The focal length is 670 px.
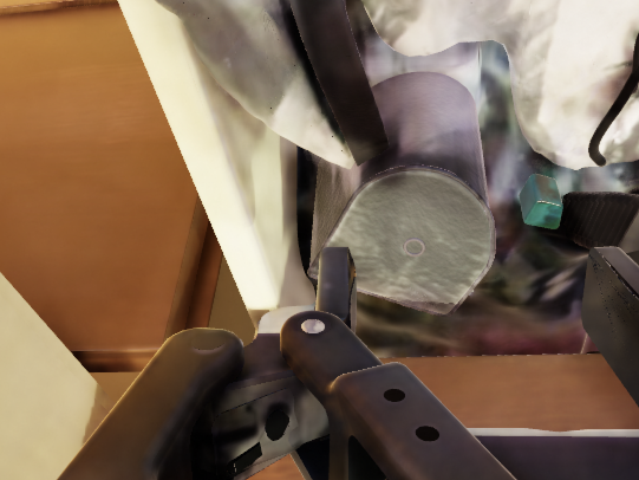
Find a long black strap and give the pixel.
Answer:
(336, 37)

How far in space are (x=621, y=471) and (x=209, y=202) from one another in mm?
134

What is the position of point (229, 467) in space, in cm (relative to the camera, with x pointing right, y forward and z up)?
(-1.6, 11.6, -3.9)

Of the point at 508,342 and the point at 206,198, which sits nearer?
the point at 206,198

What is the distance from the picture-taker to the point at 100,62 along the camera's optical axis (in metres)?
0.342

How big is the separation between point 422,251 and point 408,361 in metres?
0.035

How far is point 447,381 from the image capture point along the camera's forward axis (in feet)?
0.663

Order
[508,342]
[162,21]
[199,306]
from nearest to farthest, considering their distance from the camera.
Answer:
[162,21]
[199,306]
[508,342]

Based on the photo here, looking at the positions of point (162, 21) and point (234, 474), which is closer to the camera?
point (234, 474)

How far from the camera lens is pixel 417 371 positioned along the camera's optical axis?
0.674 feet

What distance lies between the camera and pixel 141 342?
230 mm

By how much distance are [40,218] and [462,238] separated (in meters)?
0.174

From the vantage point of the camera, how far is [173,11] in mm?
145

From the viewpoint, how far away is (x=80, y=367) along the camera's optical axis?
0.725 ft

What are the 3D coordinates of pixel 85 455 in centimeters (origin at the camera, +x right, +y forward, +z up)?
(-3.1, 8.9, -2.8)

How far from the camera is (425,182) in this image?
0.668 feet

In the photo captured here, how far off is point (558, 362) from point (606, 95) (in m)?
0.093

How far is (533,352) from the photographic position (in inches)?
13.22
